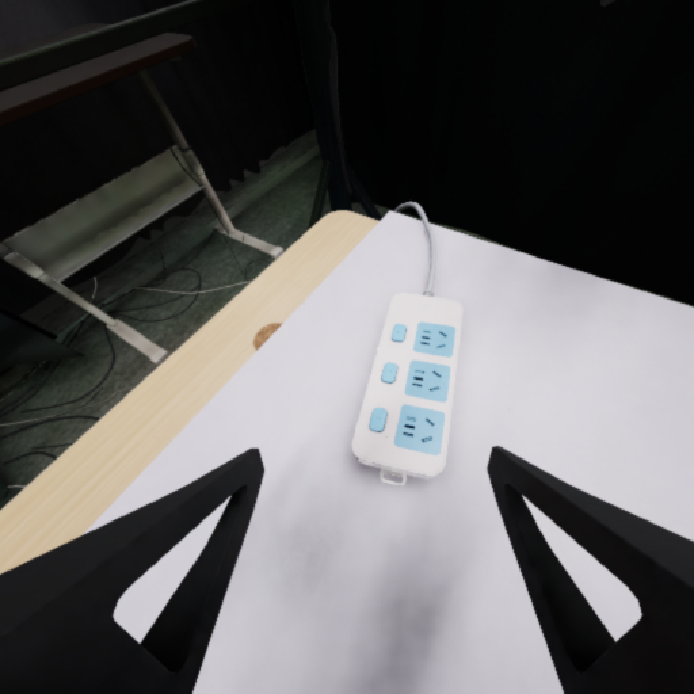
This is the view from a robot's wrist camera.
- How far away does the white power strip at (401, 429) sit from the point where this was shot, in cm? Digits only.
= 17.7
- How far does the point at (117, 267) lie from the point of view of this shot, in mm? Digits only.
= 1580
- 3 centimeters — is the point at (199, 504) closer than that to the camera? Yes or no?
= no
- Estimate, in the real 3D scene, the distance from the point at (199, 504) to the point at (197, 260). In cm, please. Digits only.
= 166.1
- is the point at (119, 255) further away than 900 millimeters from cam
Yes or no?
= yes
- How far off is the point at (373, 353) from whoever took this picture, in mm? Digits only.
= 254
